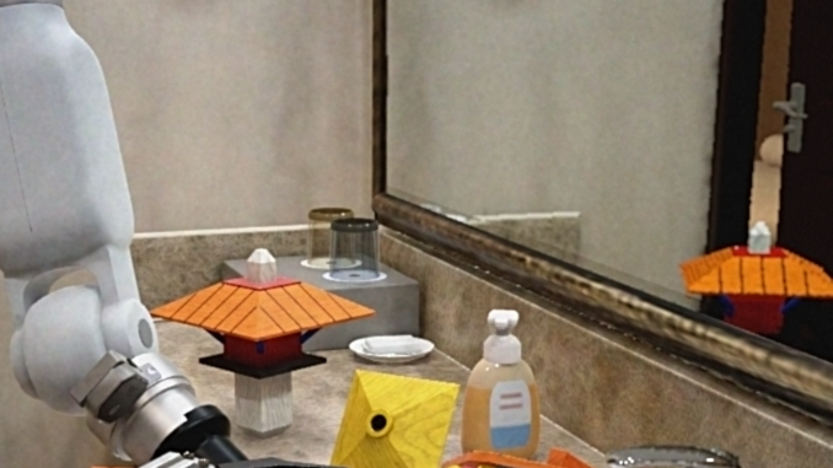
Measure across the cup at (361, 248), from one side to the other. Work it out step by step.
Real size ≈ 6.6 cm
Edge pixels: (330, 248), (379, 248)
Size in the image = 379 - 330 = 49 px
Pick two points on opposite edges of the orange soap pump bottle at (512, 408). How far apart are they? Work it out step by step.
Real size ≈ 7.9 cm
Edge pixels: (463, 405), (539, 410)
Size in the image = sqrt((539 - 463)^2 + (410 - 405)^2) = 76 px
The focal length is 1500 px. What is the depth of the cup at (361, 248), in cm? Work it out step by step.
Depth = focal length * real size / size in the image = 1500 * 6.6 / 49 = 202.0 cm
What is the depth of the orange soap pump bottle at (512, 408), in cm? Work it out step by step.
Depth = focal length * real size / size in the image = 1500 * 7.9 / 76 = 155.9 cm
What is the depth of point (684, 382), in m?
1.396
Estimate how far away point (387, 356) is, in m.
1.929
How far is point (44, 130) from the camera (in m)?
1.055
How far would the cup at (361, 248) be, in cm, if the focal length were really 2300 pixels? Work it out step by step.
Depth = focal length * real size / size in the image = 2300 * 6.6 / 49 = 309.8 cm
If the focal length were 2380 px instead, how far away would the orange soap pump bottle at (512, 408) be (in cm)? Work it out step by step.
Depth = focal length * real size / size in the image = 2380 * 7.9 / 76 = 247.4 cm
